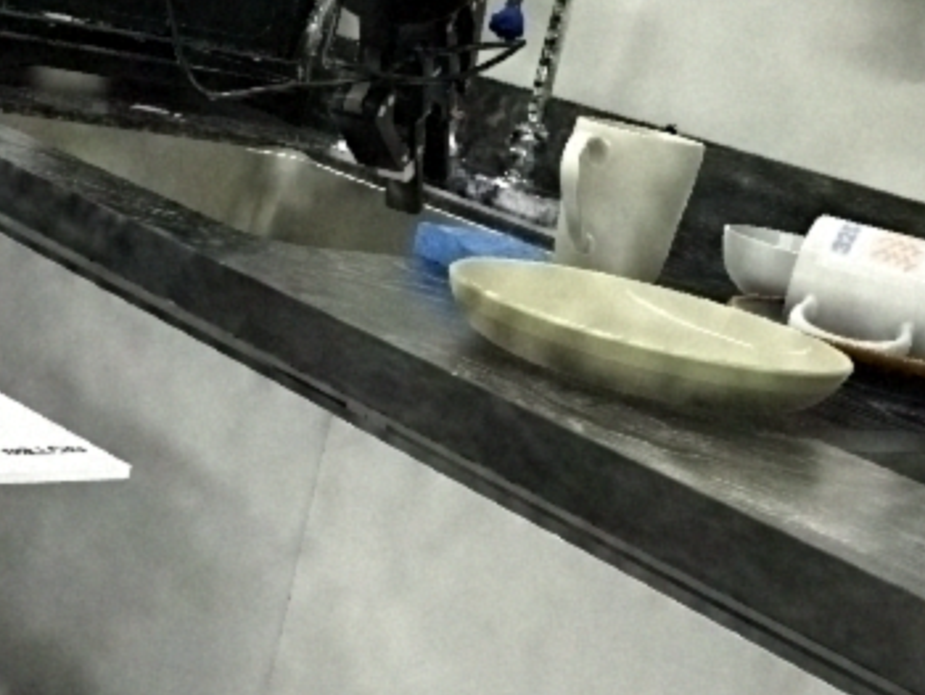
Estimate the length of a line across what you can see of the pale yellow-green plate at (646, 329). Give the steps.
Actual size ≈ 20.8 cm
Edges: (452, 292), (837, 388)
Size in pixels = sqrt((837 - 452)^2 + (388 - 292)^2) = 397 px
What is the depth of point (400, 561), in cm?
100.3
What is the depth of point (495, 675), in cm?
94.5
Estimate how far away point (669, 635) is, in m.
0.855
